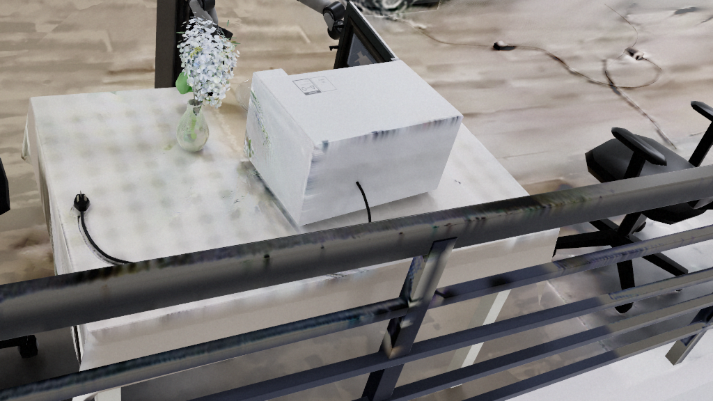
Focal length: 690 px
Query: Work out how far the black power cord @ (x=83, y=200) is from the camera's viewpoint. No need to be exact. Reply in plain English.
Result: I'd estimate 1.6 meters.
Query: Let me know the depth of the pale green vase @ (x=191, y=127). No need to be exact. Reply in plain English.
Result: I'd say 1.8 meters.
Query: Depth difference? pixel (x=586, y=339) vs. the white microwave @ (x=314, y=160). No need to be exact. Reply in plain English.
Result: Pixel (x=586, y=339) is farther by 0.5 meters.
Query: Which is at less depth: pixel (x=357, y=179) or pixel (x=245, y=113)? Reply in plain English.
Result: Pixel (x=357, y=179), it seems.
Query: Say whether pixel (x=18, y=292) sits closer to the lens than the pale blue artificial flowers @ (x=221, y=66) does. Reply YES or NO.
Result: YES
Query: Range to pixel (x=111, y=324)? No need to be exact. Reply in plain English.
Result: About 1.4 meters from the camera.
